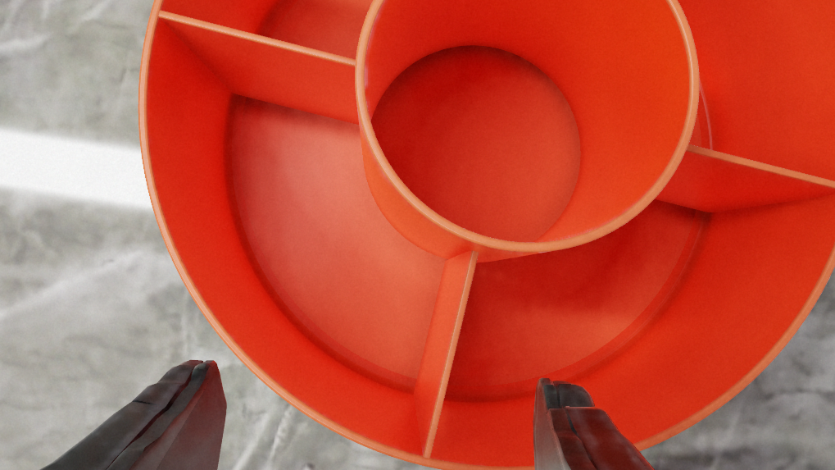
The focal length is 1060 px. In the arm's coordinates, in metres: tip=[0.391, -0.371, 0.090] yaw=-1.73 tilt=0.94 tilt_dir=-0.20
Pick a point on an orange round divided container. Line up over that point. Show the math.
Orange round divided container: at (569, 58)
Spot straight below the gripper: (367, 325)
Gap right in the picture ≈ 0.049 m
Gap up in the picture ≈ 0.068 m
Picture right, in the arm's axes = (cos(yaw), sin(yaw)) = (cos(-1.73), sin(-1.73)) = (-0.159, -0.987)
Picture up, in the arm's axes = (-sin(yaw), cos(yaw)) = (0.987, -0.159)
Move = gap right * picture right + gap up * picture up = 0.049 * (-0.159, -0.987) + 0.068 * (0.987, -0.159) = (0.059, -0.059) m
Goal = tip + move = (0.391, -0.371) + (0.059, -0.059) = (0.450, -0.430) m
Length of the move = sqrt(0.059^2 + (-0.059)^2) = 0.083 m
Lined up already (within 0.02 m)? 0.083 >= 0.02, so no
